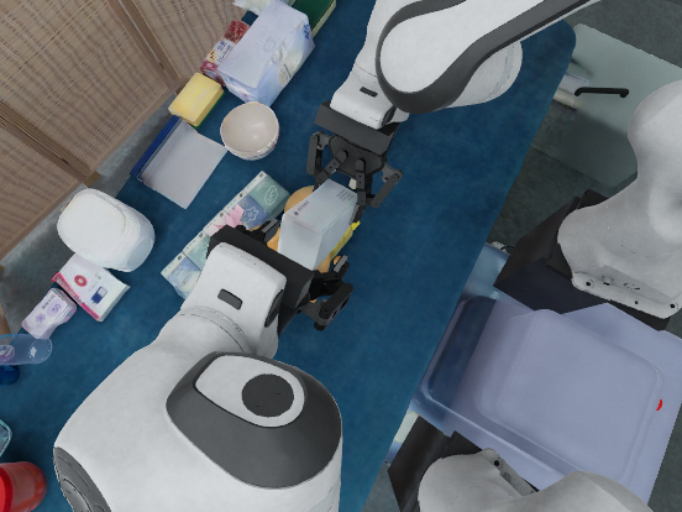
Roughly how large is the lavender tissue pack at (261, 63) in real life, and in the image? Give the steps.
True size ≈ 22.3 cm
Opposite edges: (236, 96), (302, 13)
Size in the image = √((302 − 236)² + (96 − 13)²) = 106 px
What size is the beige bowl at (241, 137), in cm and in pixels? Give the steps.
True size ≈ 11.8 cm
Opposite edges: (223, 142), (276, 116)
Size in the image = √((276 − 223)² + (142 − 116)²) = 59 px
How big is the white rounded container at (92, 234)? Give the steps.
True size ≈ 17.5 cm
Opposite edges: (62, 207), (148, 255)
Size in the image = √((148 − 62)² + (255 − 207)²) = 98 px
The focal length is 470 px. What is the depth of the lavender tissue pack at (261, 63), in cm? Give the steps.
Depth = focal length × true size / size in the image = 470 × 22.3 / 106 = 98.9 cm
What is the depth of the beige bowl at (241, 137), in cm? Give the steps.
Depth = focal length × true size / size in the image = 470 × 11.8 / 59 = 94.0 cm
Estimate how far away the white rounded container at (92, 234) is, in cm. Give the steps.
Depth = focal length × true size / size in the image = 470 × 17.5 / 98 = 83.9 cm
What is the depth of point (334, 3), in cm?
106.8
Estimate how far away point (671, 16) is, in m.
1.84
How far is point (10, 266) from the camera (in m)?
1.77
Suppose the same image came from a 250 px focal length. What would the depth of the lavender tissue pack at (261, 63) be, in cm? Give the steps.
Depth = focal length × true size / size in the image = 250 × 22.3 / 106 = 52.6 cm
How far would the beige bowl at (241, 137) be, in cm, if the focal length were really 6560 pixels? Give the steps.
Depth = focal length × true size / size in the image = 6560 × 11.8 / 59 = 1312.0 cm
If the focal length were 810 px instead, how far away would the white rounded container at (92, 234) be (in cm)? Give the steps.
Depth = focal length × true size / size in the image = 810 × 17.5 / 98 = 144.6 cm
